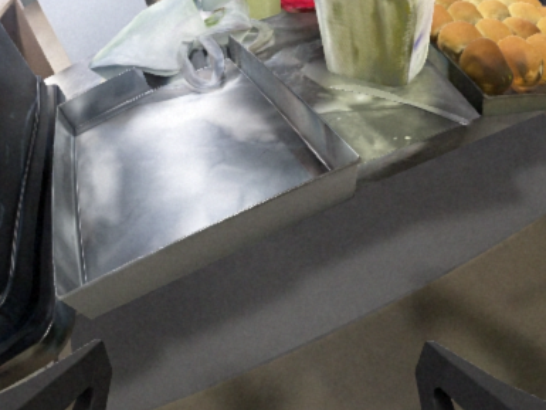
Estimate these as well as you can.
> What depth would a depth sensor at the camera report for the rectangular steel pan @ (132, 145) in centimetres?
51.1 cm
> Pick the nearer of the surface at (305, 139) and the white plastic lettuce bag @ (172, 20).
The surface at (305, 139)
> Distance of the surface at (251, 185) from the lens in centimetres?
41.6 cm
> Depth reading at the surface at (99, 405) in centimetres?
9.2 cm
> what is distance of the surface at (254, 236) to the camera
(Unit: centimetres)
35.7 cm
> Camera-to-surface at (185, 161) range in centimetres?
46.4 cm
